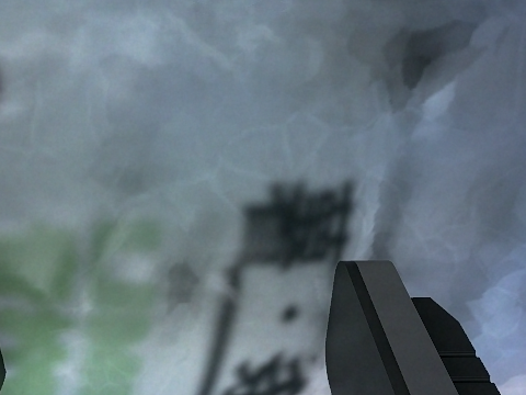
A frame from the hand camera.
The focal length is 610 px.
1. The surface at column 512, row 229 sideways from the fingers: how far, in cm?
5.4 centimeters right or so.
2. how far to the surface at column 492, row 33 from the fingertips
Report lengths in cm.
About 6.1 centimeters straight-line.
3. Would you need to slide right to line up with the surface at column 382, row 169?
yes
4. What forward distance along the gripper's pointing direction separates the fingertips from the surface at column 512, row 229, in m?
Roughly 0.013 meters ahead of the tips.
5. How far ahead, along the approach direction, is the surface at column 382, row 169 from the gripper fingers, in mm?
Around 13 millimeters forward.
